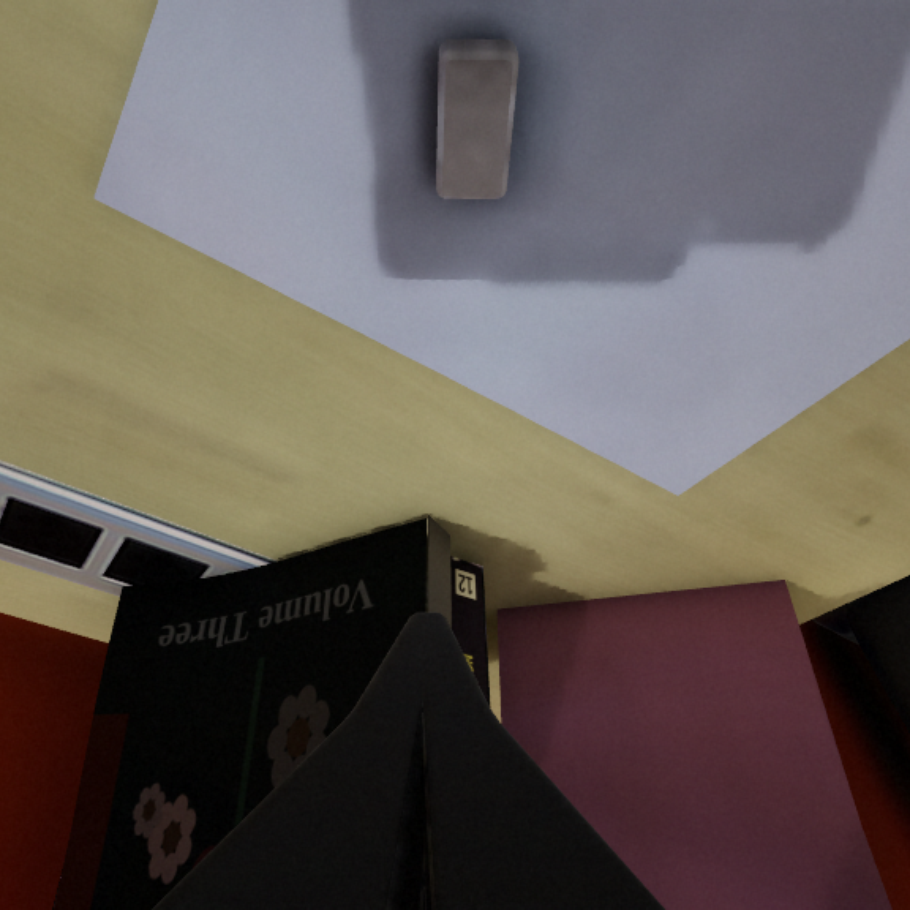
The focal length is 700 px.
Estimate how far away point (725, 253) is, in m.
0.19
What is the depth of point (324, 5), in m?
0.15
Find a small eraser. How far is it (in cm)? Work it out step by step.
Pixel: (463, 73)
Edge pixels: (437, 118), (513, 119)
Apparent size = √((513 − 437)² + (119 − 118)²) = 76 px
True size ≈ 1.7 cm
Depth = focal length × true size ÷ apparent size = 700 × 1.7 ÷ 76 = 15.7 cm
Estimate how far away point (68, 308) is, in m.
0.21
